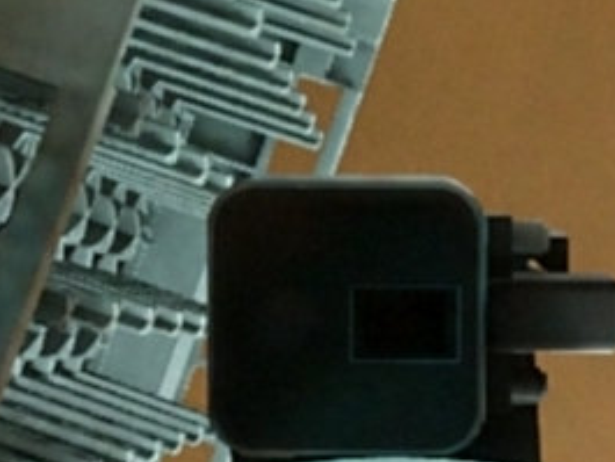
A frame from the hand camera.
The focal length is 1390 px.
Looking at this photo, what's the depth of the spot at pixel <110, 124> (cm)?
Roughly 35.7 centimeters from the viewpoint.
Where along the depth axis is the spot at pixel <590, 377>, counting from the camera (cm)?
Looks like 85.6 centimeters.
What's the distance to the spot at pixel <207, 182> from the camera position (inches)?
Depth: 20.4 inches.
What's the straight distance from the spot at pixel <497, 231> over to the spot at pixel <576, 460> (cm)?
That's roughly 66.3 centimeters.
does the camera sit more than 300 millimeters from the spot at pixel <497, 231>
No.
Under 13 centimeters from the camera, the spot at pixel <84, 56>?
No.
